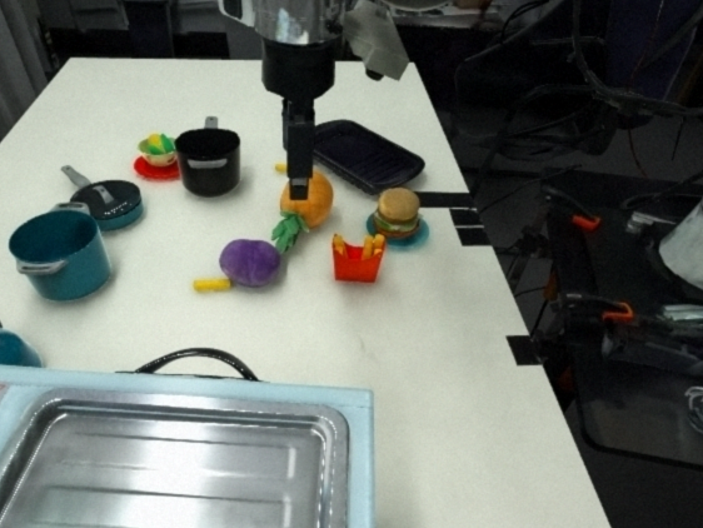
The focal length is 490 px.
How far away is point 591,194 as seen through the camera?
94.9 cm

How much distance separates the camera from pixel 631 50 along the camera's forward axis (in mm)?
1599

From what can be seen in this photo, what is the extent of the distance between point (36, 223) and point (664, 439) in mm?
857

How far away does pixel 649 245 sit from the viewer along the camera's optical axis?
2.698 feet

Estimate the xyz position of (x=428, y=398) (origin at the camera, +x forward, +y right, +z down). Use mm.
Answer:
(605, 92, 165)

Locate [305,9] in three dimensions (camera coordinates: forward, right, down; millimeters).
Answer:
(440, -41, -221)

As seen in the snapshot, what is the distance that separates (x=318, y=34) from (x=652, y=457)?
22.79 inches

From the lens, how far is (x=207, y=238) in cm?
79.5

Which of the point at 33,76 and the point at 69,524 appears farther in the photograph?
the point at 33,76

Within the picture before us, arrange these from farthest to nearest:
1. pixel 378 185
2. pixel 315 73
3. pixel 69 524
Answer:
pixel 378 185 → pixel 315 73 → pixel 69 524

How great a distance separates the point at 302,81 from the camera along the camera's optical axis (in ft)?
1.614

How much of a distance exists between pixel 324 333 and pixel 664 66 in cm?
152.7

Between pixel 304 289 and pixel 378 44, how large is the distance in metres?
0.367

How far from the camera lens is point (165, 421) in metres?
0.343

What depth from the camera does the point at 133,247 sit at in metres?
0.767

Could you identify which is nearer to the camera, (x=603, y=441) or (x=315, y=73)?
(x=315, y=73)

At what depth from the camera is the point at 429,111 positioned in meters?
1.177
